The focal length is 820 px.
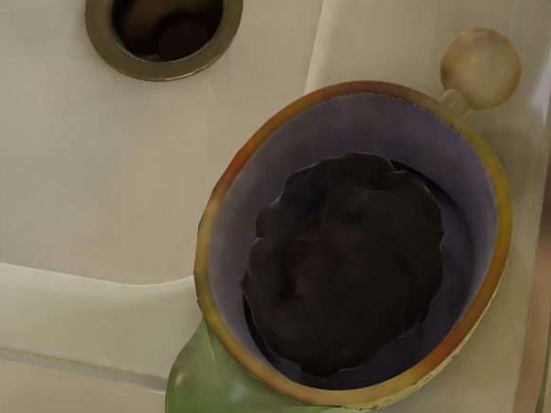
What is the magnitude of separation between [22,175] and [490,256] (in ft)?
1.286

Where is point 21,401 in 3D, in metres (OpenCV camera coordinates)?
(-0.099, 0.076, 0.323)

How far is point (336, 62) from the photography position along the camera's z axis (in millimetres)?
342

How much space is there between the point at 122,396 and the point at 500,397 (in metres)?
0.144

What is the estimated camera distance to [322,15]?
36.1 cm

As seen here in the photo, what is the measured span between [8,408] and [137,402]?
5.1 cm

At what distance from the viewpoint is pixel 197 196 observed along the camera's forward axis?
548 mm

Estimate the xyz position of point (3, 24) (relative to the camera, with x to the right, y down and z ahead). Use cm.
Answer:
(-19.3, -12.9, 60.7)

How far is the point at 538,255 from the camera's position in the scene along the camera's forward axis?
0.309 meters

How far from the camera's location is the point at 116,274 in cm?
53.5

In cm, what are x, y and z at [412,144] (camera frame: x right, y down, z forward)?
(5.0, -2.3, 29.9)

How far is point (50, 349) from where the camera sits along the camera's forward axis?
0.326 meters

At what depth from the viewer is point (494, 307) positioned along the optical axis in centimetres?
30.4

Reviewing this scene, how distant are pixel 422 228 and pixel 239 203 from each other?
0.064m

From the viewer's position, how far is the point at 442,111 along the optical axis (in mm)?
260

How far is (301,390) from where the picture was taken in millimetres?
240

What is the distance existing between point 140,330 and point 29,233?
0.843 feet

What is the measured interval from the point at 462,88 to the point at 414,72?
0.070 meters
